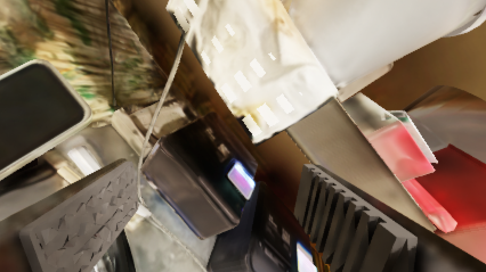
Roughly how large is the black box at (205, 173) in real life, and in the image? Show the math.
True size ≈ 17.0 cm
Edge pixels: (168, 132), (241, 213)
Size in the image = sqrt((241 - 168)^2 + (213 - 132)^2) = 109 px
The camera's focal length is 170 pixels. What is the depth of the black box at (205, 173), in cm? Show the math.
Depth = focal length * true size / size in the image = 170 * 17.0 / 109 = 26.5 cm
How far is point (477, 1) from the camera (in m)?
0.088
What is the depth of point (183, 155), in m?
0.252
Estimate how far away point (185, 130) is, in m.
0.284
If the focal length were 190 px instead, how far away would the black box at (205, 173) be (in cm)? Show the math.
Depth = focal length * true size / size in the image = 190 * 17.0 / 109 = 29.6 cm
